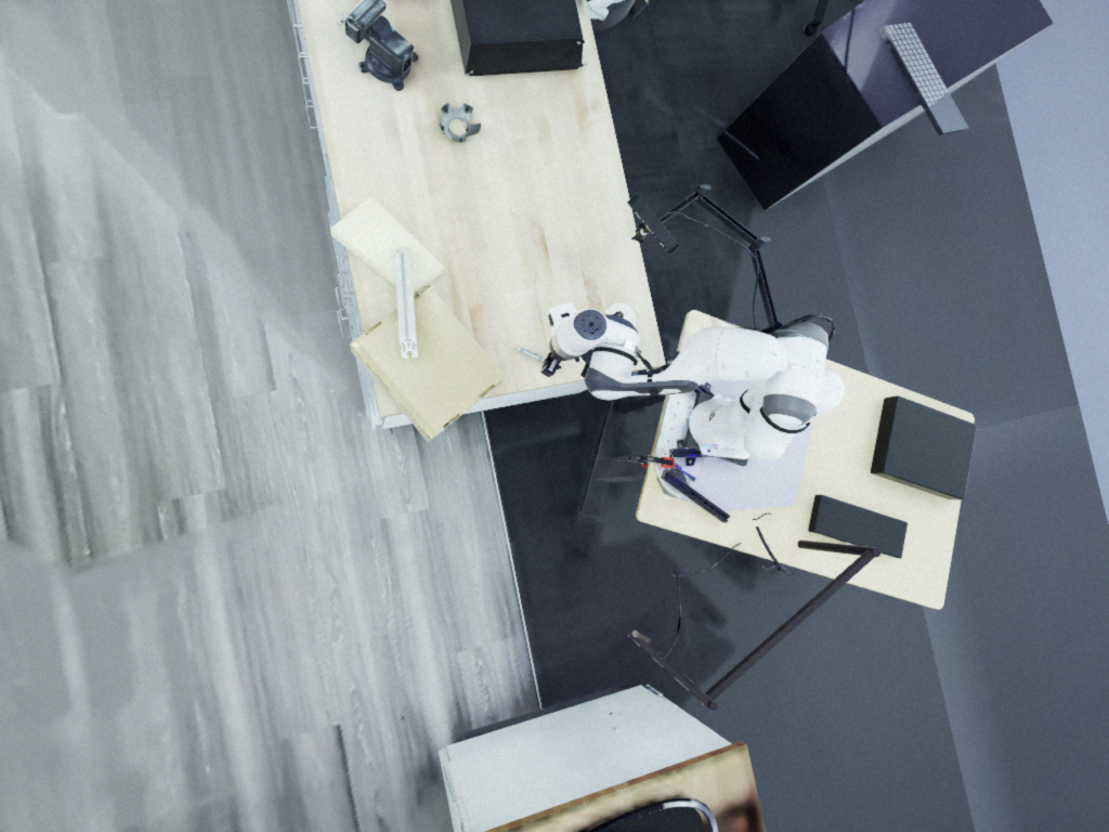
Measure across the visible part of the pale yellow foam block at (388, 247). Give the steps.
True span: about 13.1 cm
Endpoints: (371, 266), (406, 229)
Span in the image = sqrt((406 - 371)^2 + (266 - 229)^2) = 51 px
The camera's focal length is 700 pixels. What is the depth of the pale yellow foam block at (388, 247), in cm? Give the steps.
Depth = focal length * true span / span in the image = 700 * 13.1 / 51 = 179.8 cm
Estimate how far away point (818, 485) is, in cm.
220.7
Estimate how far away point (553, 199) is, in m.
1.97
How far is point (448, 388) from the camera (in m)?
1.75
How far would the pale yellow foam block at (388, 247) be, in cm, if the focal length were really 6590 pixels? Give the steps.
Depth = focal length * true span / span in the image = 6590 * 13.1 / 51 = 1692.7 cm
